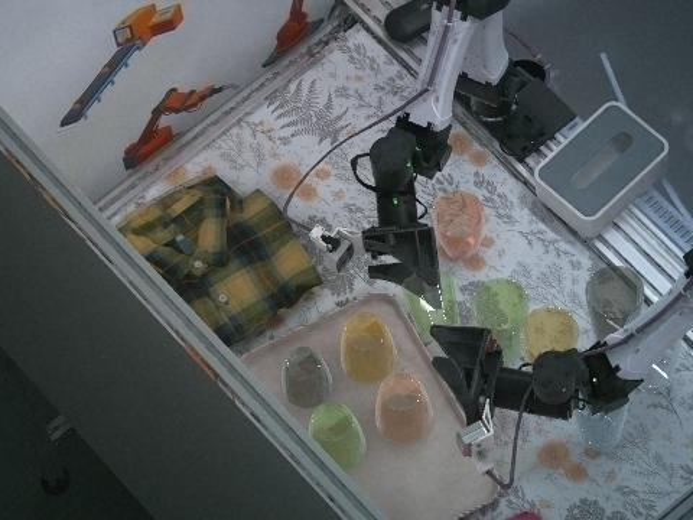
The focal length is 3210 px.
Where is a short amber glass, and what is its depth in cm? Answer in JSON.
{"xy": [368, 338], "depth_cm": 465.0}
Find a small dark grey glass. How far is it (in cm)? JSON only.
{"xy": [301, 384], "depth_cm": 465.3}
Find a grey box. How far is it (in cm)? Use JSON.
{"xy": [640, 182], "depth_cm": 476.4}
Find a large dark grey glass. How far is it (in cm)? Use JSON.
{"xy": [604, 296], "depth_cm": 467.2}
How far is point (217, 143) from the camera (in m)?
4.930
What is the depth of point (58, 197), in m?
3.850
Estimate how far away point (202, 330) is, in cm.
374.9
